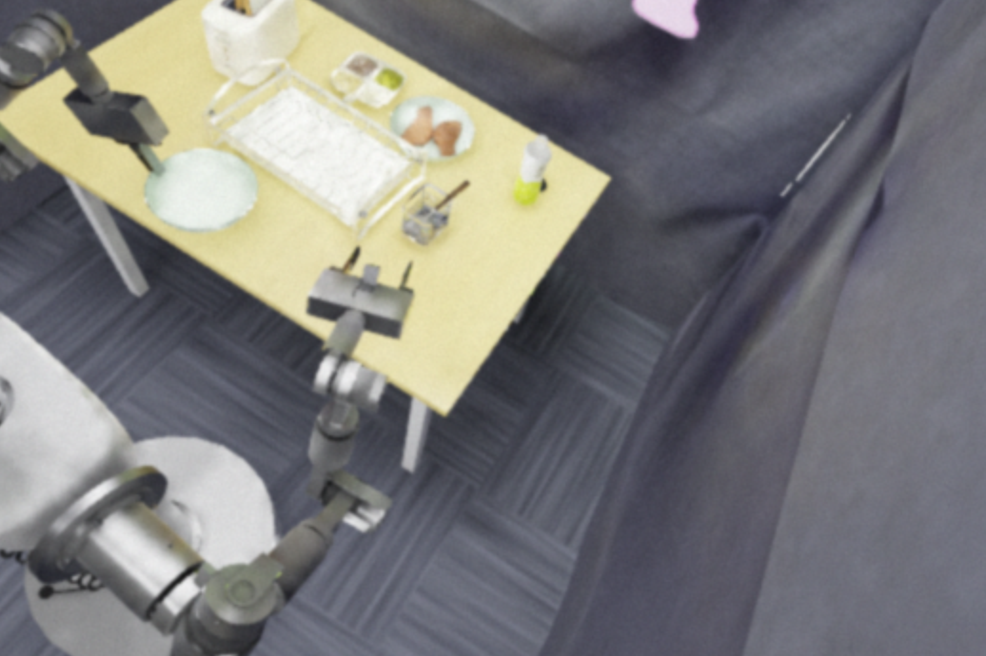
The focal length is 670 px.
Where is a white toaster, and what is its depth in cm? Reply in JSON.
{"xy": [235, 29], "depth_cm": 151.0}
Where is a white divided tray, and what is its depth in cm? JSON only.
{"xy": [368, 88], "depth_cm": 171.8}
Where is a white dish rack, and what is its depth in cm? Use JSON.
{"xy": [301, 78], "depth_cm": 160.5}
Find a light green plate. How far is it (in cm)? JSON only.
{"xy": [200, 198], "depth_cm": 139.1}
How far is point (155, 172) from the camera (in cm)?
136.4
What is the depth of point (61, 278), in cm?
207.3
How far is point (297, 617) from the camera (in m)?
1.770
